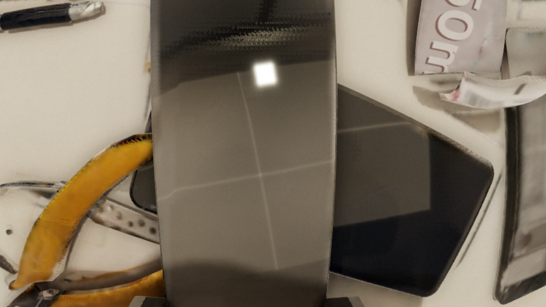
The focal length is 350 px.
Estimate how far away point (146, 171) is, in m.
0.135
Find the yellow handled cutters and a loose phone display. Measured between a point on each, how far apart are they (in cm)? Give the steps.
Yellow handled cutters: pixel (39, 248), depth ≈ 14.2 cm
Loose phone display: pixel (252, 185), depth ≈ 12.3 cm
Difference across the image ≈ 10.5 cm
Depth difference = 14.2 - 12.3 = 1.9 cm
Straight-line distance = √(difference across the image² + depth difference²) = √(10.5² + 1.9²) = 10.7 cm
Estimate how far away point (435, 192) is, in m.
0.137
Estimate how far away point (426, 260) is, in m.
0.147
